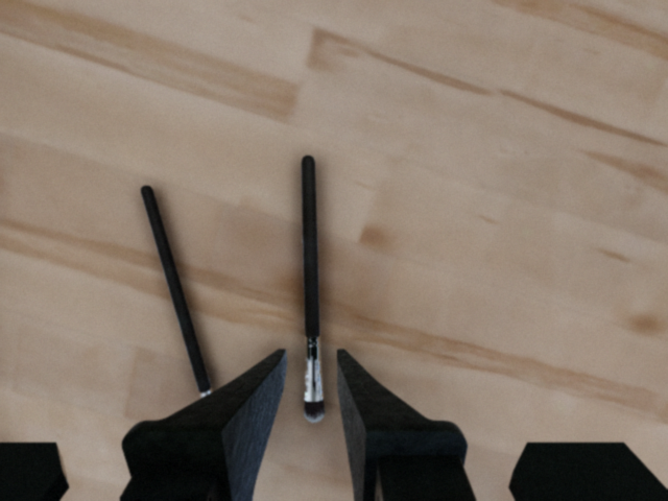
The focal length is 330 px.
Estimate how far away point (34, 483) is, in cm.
7.6
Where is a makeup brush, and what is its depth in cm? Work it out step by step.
Pixel: (315, 385)
Edge pixels: (311, 156), (314, 422)
Size in the image = sqrt((314 - 311)**2 + (422 - 156)**2) = 266 px
Actual size ~ 13.5 cm
Distance = focal length * actual size / size in the image = 330 * 13.5 / 266 = 16.7 cm
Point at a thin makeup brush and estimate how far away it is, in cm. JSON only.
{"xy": [172, 283], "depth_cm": 16.0}
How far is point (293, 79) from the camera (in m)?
0.15
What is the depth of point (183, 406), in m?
0.18
